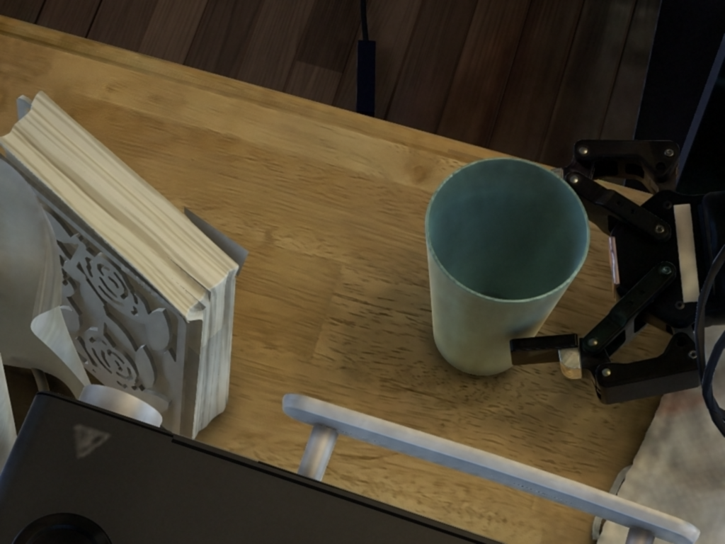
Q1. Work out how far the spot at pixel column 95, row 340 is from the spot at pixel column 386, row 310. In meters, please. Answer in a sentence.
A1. The vector from the spot at pixel column 95, row 340 to the spot at pixel column 386, row 310 has a length of 0.18m.

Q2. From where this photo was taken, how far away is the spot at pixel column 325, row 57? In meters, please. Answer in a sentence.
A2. By my estimate, the spot at pixel column 325, row 57 is 2.45m from the camera.

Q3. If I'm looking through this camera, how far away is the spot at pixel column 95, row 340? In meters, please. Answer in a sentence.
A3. From where the picture was taken, the spot at pixel column 95, row 340 is about 1.23m away.

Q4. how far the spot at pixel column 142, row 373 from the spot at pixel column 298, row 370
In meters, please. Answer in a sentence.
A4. Measured in 3D, the distance from the spot at pixel column 142, row 373 to the spot at pixel column 298, row 370 is 0.11m.

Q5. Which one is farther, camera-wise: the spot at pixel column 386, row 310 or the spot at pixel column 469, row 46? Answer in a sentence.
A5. Checking the spot at pixel column 386, row 310 against the spot at pixel column 469, row 46, the farther from the camera turns out to be the spot at pixel column 469, row 46.

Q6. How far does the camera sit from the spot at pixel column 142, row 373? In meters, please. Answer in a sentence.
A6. The camera sees the spot at pixel column 142, row 373 at a depth of 1.20m.

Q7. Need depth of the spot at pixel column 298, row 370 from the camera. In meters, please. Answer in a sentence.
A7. From where the picture was taken, the spot at pixel column 298, row 370 is about 1.27m away.

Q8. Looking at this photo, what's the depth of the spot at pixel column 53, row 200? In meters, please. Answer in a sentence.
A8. The camera sees the spot at pixel column 53, row 200 at a depth of 1.13m.

